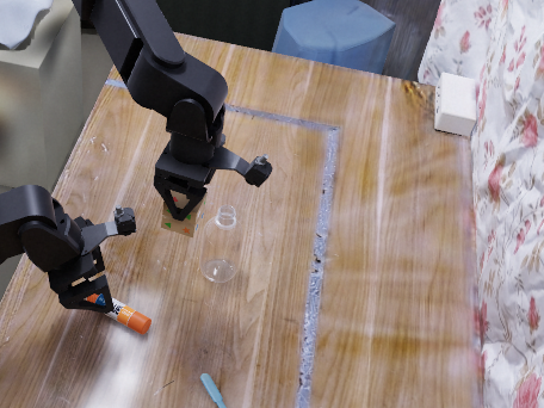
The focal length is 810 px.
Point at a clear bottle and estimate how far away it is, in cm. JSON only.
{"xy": [224, 259], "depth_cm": 123.9}
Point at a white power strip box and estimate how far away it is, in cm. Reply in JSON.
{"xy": [449, 106], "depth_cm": 159.5}
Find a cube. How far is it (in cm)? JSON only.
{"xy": [171, 223], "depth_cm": 110.3}
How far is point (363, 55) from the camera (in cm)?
273.0
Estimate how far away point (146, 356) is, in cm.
118.2
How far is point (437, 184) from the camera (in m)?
1.512
